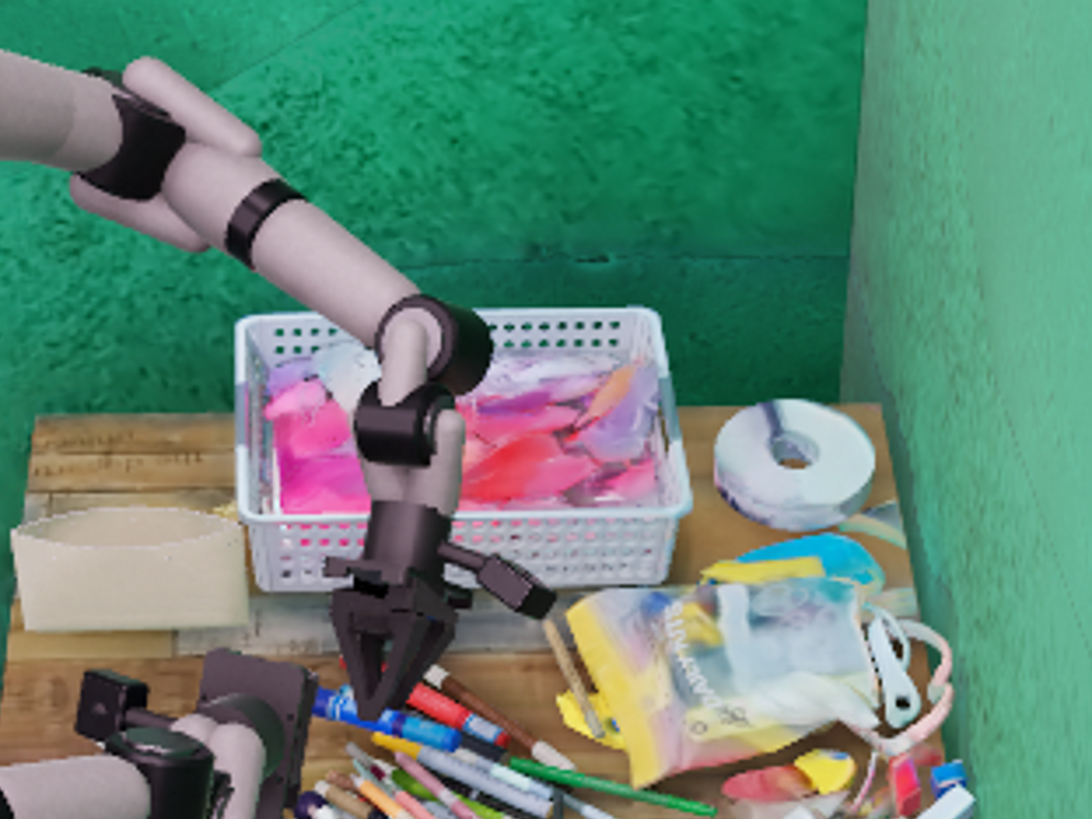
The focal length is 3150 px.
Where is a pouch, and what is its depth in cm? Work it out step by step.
Location: (99, 561)
Edges: (18, 572), (244, 565)
Size in pixels = sqrt((244 - 18)^2 + (572 - 565)^2) = 226 px
Real size: about 16.6 cm
Depth = focal length * real size / size in pixels = 3150 * 16.6 / 226 = 231.4 cm
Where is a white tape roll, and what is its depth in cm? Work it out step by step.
Location: (736, 449)
Edges: (714, 465), (874, 465)
Size in pixels = 874 - 714 = 160 px
Real size: about 12.5 cm
Depth = focal length * real size / size in pixels = 3150 * 12.5 / 160 = 246.1 cm
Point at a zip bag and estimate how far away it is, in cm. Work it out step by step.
Location: (750, 684)
Edges: (602, 694), (860, 625)
Size in pixels = sqrt((860 - 602)^2 + (694 - 625)^2) = 267 px
Real size: about 19.5 cm
Depth = focal length * real size / size in pixels = 3150 * 19.5 / 267 = 230.1 cm
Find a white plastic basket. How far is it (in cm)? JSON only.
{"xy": [645, 351], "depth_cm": 251.2}
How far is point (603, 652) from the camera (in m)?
2.305
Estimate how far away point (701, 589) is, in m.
2.314
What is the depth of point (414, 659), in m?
2.098
